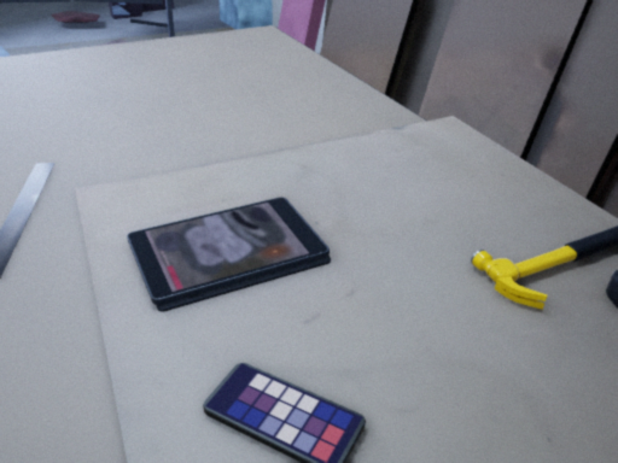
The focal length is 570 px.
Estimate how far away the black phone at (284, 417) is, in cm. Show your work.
True span ≈ 16.0 cm
Edge pixels: (216, 387), (353, 448)
Span in pixels = √((353 - 216)² + (448 - 387)²) = 150 px
Depth = focal length · true span / span in pixels = 570 · 16.0 / 150 = 60.8 cm
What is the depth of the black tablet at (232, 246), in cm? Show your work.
True span ≈ 25.5 cm
Edge pixels: (141, 273), (308, 225)
Span in pixels = √((308 - 141)² + (273 - 225)²) = 174 px
Depth = focal length · true span / span in pixels = 570 · 25.5 / 174 = 83.5 cm
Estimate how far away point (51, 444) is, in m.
0.577
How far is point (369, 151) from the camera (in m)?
1.112
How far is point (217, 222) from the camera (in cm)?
87.4
